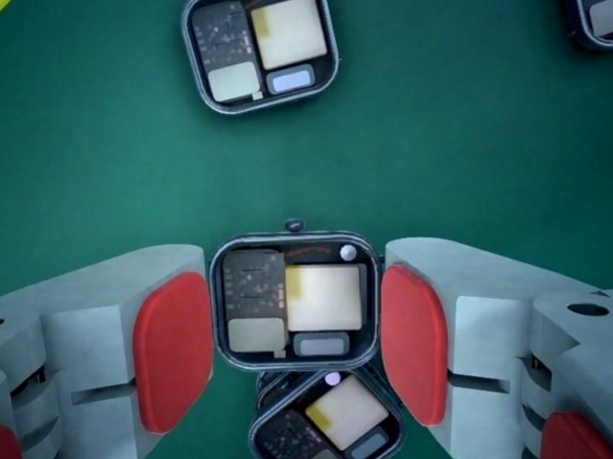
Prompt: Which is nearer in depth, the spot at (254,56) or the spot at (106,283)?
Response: The spot at (106,283).

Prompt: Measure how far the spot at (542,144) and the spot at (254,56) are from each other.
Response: 10.0 centimetres.

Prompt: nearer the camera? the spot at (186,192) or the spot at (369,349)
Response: The spot at (369,349).

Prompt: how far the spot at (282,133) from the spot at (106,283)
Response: 8.4 centimetres.

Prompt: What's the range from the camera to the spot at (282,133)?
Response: 16.7 centimetres.

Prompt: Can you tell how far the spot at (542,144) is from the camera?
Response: 16.8 centimetres.

